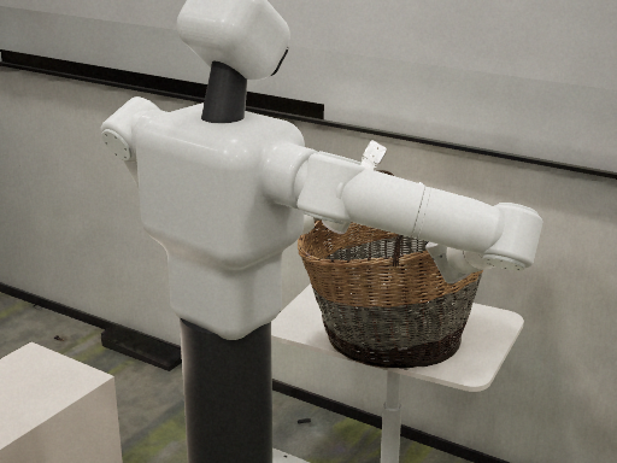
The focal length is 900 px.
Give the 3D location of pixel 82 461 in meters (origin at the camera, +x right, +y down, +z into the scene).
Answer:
(-0.547, 0.556, 2.183)

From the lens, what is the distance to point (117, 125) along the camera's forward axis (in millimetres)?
1637

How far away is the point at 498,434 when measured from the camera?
103.82 inches

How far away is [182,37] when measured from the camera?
1478 millimetres

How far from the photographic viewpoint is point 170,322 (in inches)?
126.87

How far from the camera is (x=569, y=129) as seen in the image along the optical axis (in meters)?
2.21

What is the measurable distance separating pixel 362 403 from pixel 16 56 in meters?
1.69

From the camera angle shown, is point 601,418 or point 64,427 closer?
point 64,427

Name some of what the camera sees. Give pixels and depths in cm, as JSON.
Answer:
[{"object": "small white table", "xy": [488, 324], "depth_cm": 230.7}, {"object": "black rectangular block", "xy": [133, 341], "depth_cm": 326.0}]

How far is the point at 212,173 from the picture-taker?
143.0cm

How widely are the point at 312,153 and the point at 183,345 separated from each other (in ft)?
1.51

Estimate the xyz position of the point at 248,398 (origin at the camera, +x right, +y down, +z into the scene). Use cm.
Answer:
(-11.0, 30.8, 166.3)

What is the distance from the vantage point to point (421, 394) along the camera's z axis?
273.7 centimetres

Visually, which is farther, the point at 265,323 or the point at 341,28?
the point at 341,28

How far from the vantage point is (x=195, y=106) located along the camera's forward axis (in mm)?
1597

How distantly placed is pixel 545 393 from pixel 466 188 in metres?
0.62

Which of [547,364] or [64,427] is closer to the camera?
[64,427]

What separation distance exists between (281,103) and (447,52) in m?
0.55
